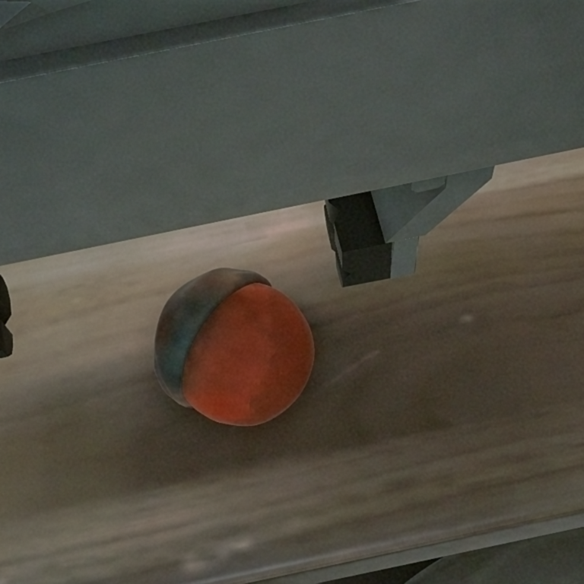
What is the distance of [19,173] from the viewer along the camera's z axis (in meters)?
0.11

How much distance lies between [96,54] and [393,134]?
0.04 m

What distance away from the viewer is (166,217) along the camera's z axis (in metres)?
0.12

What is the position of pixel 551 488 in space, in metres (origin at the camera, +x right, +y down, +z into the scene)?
(0.074, 0.056, 0.257)

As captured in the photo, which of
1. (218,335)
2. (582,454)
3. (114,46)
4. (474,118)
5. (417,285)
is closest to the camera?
(114,46)

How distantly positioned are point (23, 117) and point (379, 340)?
0.19 metres

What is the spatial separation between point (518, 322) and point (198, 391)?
4.12 inches

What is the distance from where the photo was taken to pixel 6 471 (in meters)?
0.27

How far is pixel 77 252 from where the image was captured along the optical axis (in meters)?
0.30

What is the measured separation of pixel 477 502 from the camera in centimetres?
25.7

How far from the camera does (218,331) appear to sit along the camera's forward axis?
0.24 m

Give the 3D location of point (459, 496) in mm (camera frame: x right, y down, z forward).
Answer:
(48, 59, 258)

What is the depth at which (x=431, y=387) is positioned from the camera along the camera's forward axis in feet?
0.90

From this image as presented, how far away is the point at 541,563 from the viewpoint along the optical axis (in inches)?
28.87

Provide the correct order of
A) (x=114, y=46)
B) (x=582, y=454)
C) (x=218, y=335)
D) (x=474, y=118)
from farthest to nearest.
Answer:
1. (x=582, y=454)
2. (x=218, y=335)
3. (x=474, y=118)
4. (x=114, y=46)

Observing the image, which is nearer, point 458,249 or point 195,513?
point 195,513

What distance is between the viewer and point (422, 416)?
0.884 feet

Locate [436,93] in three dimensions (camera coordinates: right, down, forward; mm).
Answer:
(18, -25, 113)

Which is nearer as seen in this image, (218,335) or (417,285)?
(218,335)

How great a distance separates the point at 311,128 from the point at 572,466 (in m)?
0.18

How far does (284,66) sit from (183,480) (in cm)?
18.4

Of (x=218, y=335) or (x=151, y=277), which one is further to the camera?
(x=151, y=277)

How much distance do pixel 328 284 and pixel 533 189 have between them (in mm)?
77
